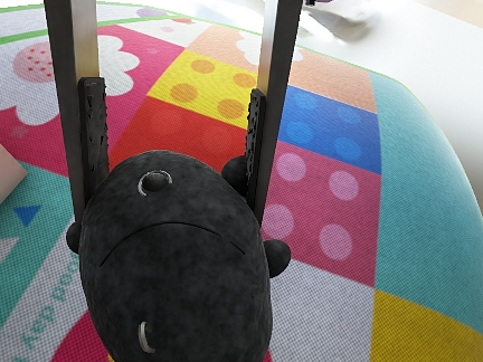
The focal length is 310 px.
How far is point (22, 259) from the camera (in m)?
0.18
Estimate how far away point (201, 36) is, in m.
0.34
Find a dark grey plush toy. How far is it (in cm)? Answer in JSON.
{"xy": [177, 229], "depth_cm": 9.6}
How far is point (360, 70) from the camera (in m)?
0.38
